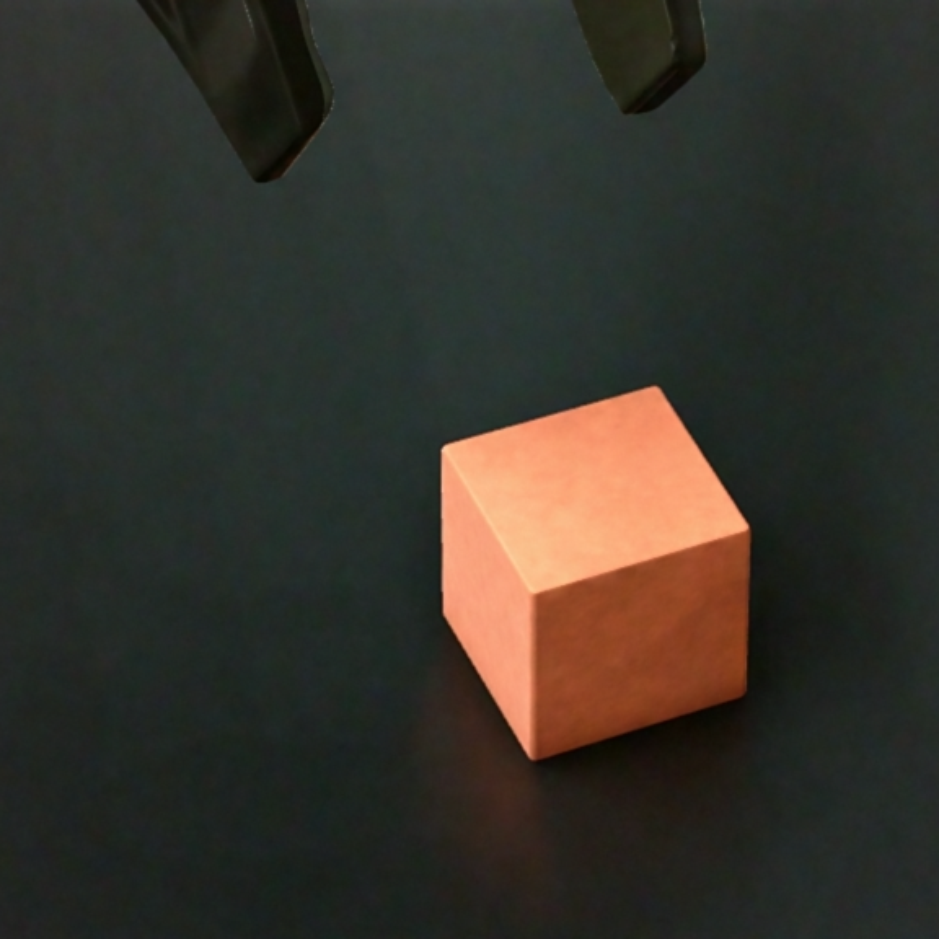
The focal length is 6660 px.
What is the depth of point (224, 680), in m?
0.999
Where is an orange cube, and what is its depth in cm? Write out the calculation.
Position in the image: (543, 563)
Opposite edges: (548, 415), (645, 726)
Size in the image = √((645 - 548)² + (726 - 415)²) = 326 px
Real size ≈ 4.8 cm
Distance from the camera = focal length × real size / size in the image = 6660 × 4.8 / 326 = 98.1 cm
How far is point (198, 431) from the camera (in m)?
1.039
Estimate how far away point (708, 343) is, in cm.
105.4
